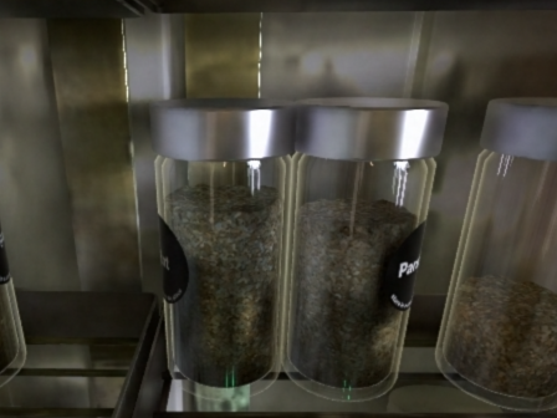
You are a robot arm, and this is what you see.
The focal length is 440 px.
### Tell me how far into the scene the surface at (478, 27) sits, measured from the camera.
It's roughly 0.163m from the lens.

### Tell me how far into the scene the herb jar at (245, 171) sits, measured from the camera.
It's roughly 0.117m from the lens.

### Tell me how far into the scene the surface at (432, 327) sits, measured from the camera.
It's roughly 0.189m from the lens.

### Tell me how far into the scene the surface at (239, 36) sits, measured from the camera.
It's roughly 0.152m from the lens.

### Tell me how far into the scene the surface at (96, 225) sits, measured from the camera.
It's roughly 0.164m from the lens.

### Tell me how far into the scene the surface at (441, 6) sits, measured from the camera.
It's roughly 0.156m from the lens.

